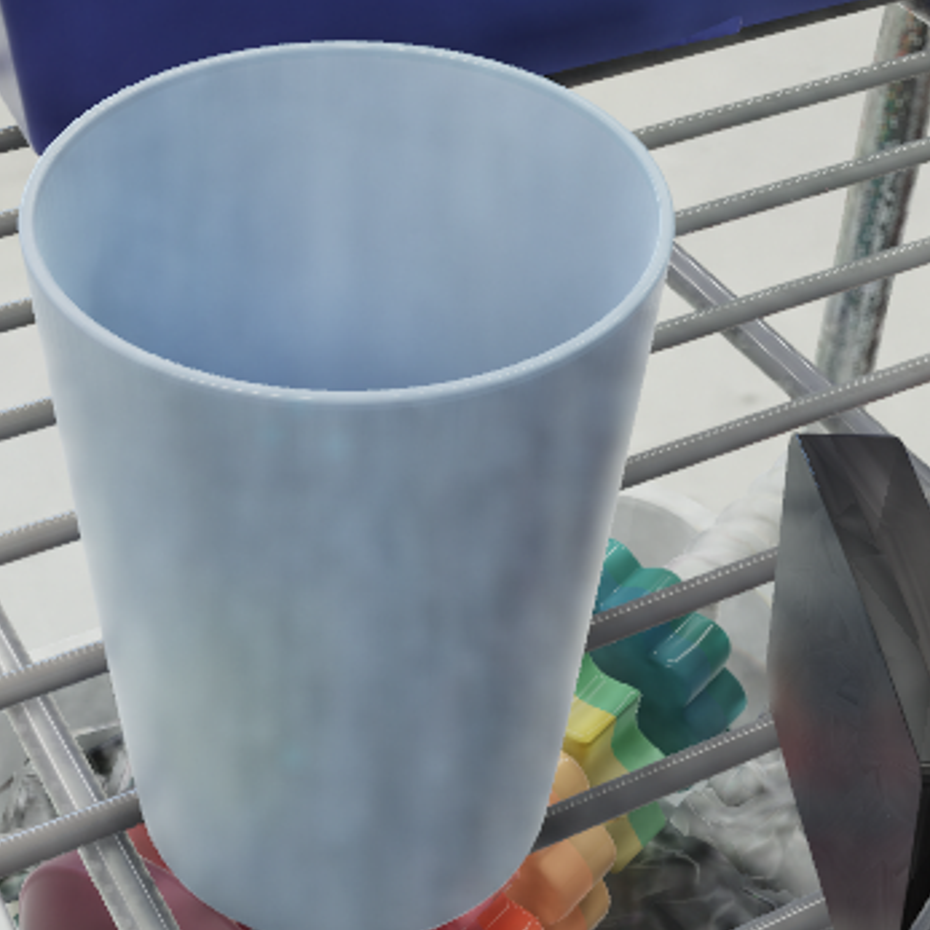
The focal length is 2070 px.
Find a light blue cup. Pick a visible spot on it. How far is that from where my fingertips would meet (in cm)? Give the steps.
Where the fingertips would meet: pixel (250, 492), depth ≈ 15.2 cm
Light blue cup: pixel (381, 682), depth ≈ 15.6 cm
Ahead = object depth − fingertip depth = 15.6 − 15.2 = 0.4 cm
Right of the fingertips ≈ 1.0 cm
Down from the fingertips ≈ 1.5 cm
Straight-line distance = √(ahead² + right² + down²) = √(0.4² + 1.0² + 1.5²) = 1.8 cm
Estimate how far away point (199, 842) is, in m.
0.177
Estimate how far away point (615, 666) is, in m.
0.736
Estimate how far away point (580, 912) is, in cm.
68.9
